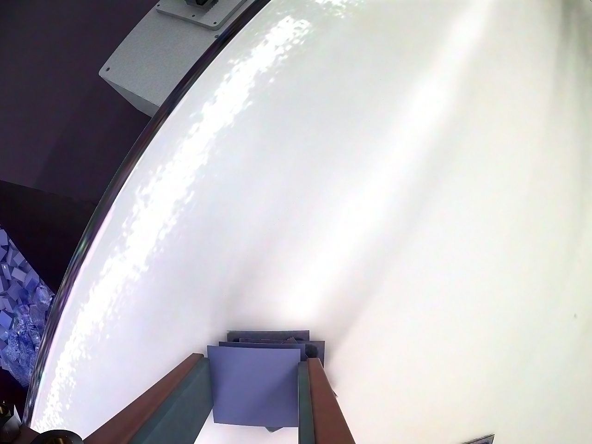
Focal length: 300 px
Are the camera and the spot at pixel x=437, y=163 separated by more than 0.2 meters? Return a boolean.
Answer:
False
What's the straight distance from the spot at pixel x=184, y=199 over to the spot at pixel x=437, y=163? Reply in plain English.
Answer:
~0.106 meters
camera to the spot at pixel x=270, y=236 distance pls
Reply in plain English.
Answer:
Roughly 0.113 meters.
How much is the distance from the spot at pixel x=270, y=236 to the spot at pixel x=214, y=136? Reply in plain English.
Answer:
That's roughly 0.047 meters.
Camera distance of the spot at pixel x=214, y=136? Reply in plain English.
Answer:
The camera is 0.116 meters from the spot at pixel x=214, y=136.
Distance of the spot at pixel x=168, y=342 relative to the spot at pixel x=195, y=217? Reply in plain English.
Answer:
~0.054 meters
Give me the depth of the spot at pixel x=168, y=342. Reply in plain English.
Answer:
Roughly 0.109 meters.
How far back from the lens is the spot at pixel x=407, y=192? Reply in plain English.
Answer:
0.114 meters or so.
